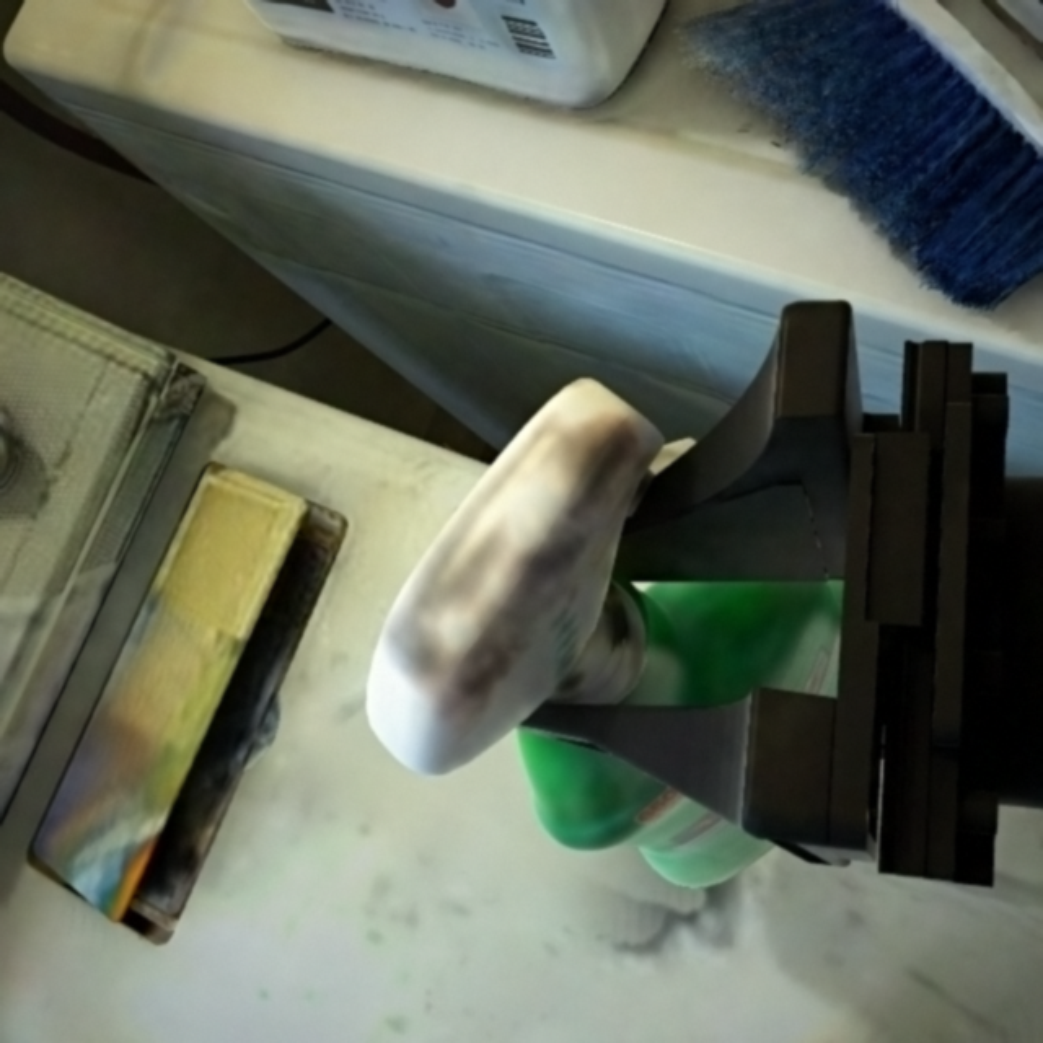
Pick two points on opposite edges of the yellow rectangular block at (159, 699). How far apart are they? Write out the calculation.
Actual size ~ 21.7 cm
Opposite edges: (74, 888), (259, 479)
Size in pixels = sqrt((259 - 74)**2 + (888 - 479)**2) = 449 px
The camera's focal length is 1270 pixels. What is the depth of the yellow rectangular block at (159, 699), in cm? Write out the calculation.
Distance = focal length * actual size / size in pixels = 1270 * 21.7 / 449 = 61.4 cm
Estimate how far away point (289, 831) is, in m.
0.603
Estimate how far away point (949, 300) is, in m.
0.461
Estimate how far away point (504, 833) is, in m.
0.563
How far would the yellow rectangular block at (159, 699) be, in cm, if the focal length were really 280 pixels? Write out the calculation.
Distance = focal length * actual size / size in pixels = 280 * 21.7 / 449 = 13.5 cm
